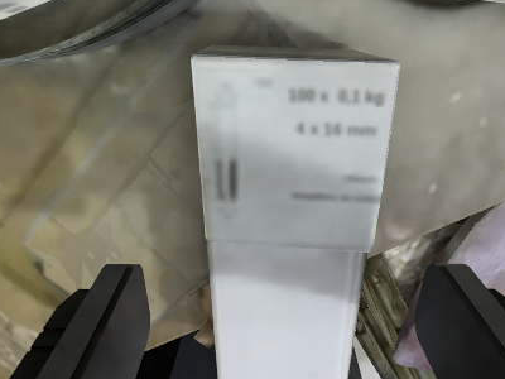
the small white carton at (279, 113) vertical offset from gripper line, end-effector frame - Up: 4.2 cm
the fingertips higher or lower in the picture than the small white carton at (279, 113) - Lower
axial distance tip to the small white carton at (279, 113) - 0.6 cm
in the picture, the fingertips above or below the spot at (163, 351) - Above
